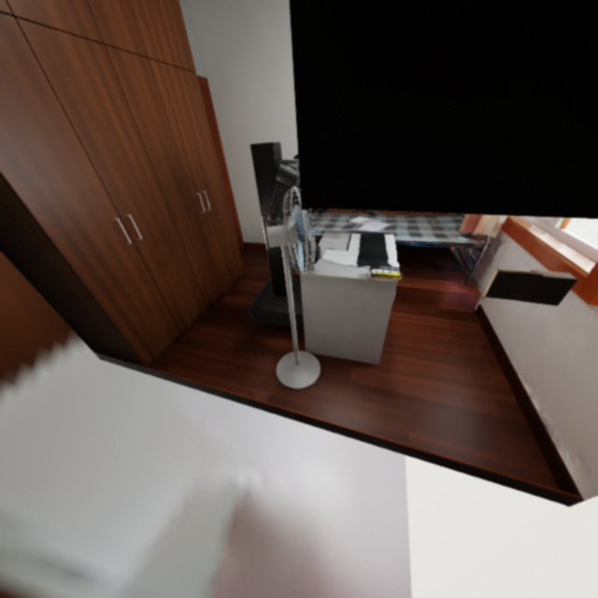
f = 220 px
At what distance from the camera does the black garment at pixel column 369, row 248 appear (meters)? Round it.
1.6

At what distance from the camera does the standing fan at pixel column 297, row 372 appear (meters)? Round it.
1.6

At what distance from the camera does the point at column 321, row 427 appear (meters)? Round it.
1.3

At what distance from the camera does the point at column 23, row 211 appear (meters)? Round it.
1.1

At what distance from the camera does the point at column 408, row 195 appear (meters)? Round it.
0.5

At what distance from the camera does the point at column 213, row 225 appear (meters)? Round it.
2.2

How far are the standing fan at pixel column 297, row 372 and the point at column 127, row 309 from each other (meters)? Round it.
1.3

